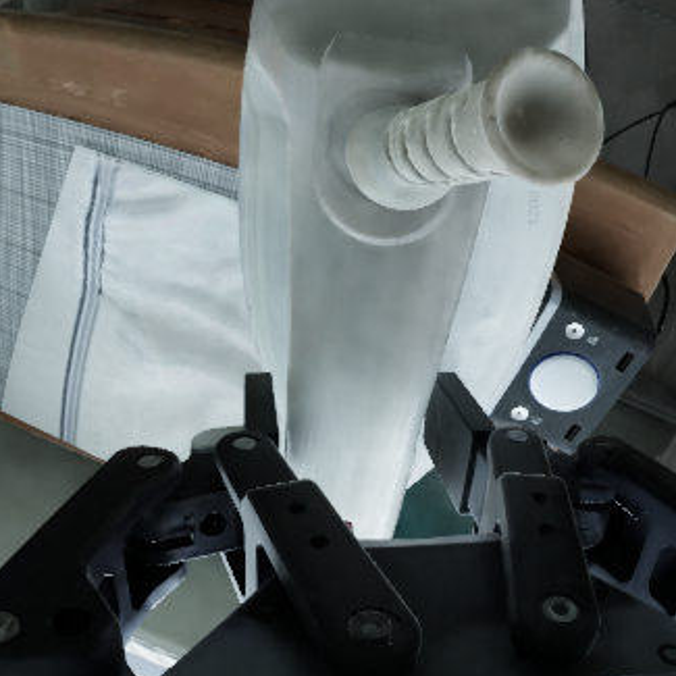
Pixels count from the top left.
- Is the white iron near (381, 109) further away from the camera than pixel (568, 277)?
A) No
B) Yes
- A) No
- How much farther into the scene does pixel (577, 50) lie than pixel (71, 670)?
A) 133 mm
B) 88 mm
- B) 88 mm
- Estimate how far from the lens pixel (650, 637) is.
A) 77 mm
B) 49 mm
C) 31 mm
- A) 77 mm
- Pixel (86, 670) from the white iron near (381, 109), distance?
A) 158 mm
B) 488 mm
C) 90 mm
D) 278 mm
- C) 90 mm
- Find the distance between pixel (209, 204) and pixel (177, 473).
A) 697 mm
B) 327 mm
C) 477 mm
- B) 327 mm
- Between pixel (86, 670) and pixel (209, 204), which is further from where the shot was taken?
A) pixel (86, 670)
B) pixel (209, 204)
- B) pixel (209, 204)
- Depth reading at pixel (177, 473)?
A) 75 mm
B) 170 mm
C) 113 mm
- C) 113 mm
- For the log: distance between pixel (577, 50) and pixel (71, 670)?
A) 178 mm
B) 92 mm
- A) 178 mm
